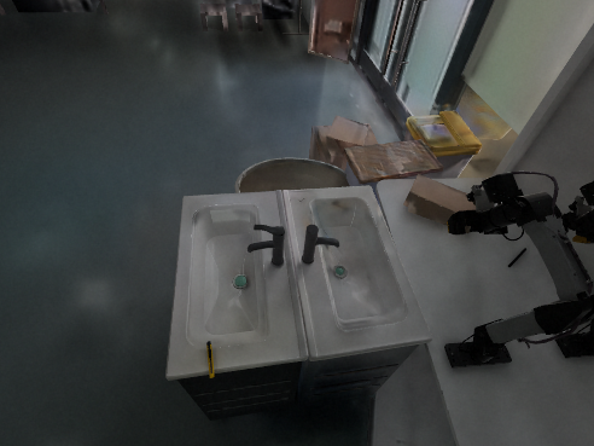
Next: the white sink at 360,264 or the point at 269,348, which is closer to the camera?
point at 269,348
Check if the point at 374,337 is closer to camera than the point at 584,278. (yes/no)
No.
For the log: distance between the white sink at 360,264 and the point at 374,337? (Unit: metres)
0.37
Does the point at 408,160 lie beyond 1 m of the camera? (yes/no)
Yes.
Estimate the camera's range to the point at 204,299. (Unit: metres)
1.21
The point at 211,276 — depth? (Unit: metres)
1.29
